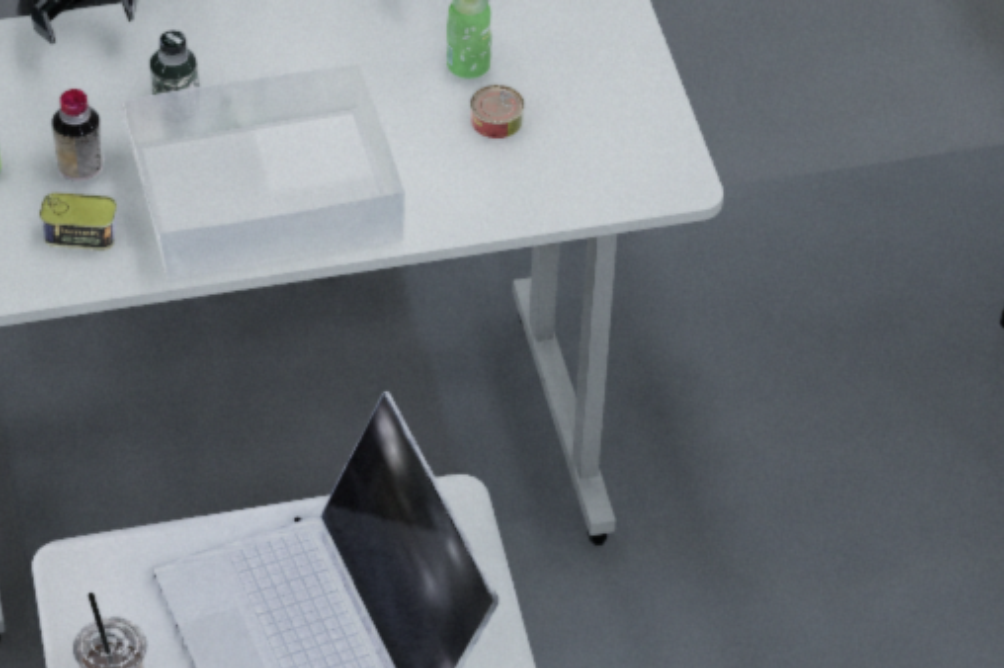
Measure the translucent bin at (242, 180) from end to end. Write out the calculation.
True span ≈ 34.2 cm
Endpoints: (144, 191), (390, 148)
Span in the image = √((390 − 144)² + (191 − 148)²) = 250 px
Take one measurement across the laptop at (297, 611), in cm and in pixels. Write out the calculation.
True span ≈ 39.1 cm
Endpoints: (193, 667), (460, 525)
Span in the image = √((460 − 193)² + (667 − 525)²) = 302 px
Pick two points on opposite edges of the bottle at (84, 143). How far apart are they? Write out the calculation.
True span ≈ 6.7 cm
Endpoints: (53, 146), (102, 142)
Span in the image = √((102 − 53)² + (146 − 142)²) = 49 px
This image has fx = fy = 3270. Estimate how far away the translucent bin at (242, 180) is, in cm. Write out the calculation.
Depth = focal length × true span / span in the image = 3270 × 34.2 / 250 = 447.3 cm
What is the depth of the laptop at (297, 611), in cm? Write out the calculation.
Depth = focal length × true span / span in the image = 3270 × 39.1 / 302 = 423.4 cm
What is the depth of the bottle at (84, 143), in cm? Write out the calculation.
Depth = focal length × true span / span in the image = 3270 × 6.7 / 49 = 447.1 cm
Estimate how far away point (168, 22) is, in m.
4.687
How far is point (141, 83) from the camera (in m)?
4.603
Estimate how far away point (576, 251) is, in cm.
547.6
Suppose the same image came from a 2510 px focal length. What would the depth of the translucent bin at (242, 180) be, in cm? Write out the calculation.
Depth = focal length × true span / span in the image = 2510 × 34.2 / 250 = 343.4 cm
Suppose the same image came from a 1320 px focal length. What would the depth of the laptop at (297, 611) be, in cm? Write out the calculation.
Depth = focal length × true span / span in the image = 1320 × 39.1 / 302 = 170.9 cm
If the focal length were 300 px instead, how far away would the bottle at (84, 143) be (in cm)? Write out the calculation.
Depth = focal length × true span / span in the image = 300 × 6.7 / 49 = 41.0 cm
